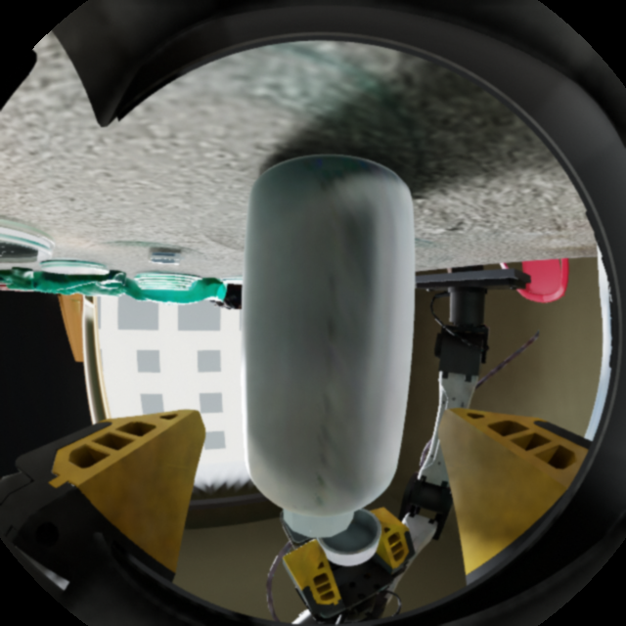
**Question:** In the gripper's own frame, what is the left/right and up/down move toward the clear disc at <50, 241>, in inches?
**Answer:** 9.0 inches left; 3.1 inches up

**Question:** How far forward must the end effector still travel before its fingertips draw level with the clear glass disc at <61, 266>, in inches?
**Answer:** roughly 6.6 inches

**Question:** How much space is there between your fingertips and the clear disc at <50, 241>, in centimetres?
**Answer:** roughly 25.3 centimetres

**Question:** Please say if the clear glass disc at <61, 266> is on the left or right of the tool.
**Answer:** left

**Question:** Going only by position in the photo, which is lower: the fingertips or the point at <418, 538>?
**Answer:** the point at <418, 538>

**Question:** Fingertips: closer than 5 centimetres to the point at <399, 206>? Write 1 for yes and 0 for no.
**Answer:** 0

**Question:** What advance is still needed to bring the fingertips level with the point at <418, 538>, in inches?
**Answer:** roughly 3.2 inches

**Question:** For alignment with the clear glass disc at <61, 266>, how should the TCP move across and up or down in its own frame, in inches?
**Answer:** 13.7 inches left; 1.8 inches up

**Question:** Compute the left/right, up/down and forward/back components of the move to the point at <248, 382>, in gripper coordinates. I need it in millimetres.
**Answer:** 27 millimetres left; 14 millimetres up; 7 millimetres forward

